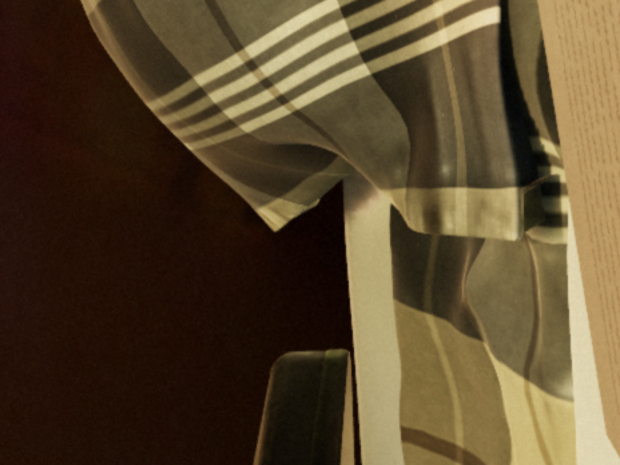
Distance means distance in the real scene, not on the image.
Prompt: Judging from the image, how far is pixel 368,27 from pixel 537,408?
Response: 0.174 m

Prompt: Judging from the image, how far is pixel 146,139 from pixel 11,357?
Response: 0.185 m

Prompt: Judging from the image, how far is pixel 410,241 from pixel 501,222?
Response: 0.216 m

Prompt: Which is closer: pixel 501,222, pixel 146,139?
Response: pixel 501,222

